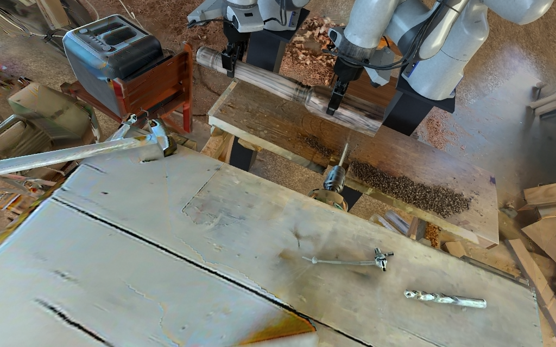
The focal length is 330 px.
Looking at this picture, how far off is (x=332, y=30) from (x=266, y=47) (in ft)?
1.422

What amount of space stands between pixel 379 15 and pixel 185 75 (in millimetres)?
1122

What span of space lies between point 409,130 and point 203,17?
837mm

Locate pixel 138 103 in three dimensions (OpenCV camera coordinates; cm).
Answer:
(-60.9, -30.6, 142.9)

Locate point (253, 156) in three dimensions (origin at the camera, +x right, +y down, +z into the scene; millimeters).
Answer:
(-130, -89, 1767)

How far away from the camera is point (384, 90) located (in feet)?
5.699

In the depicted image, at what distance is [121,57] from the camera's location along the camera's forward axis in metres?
1.303

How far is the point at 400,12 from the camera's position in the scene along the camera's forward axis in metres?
0.715

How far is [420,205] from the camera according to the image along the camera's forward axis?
3.096 feet

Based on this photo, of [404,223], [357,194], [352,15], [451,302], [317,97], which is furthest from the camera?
[404,223]

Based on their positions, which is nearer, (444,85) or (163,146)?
(163,146)

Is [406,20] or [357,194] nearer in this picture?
[406,20]

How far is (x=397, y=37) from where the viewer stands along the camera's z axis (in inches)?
28.66

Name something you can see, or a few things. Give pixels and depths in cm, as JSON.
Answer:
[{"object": "turned wooden leg", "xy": [366, 111], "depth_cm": 90.9}, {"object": "long metal bar", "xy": [18, 165], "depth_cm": 69.3}, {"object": "red brown wooden chair", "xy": [175, 92], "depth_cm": 162.2}]

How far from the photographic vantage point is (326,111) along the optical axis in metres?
0.932

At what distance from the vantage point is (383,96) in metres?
1.703

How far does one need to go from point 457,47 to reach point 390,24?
1.064 ft

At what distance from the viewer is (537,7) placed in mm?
768
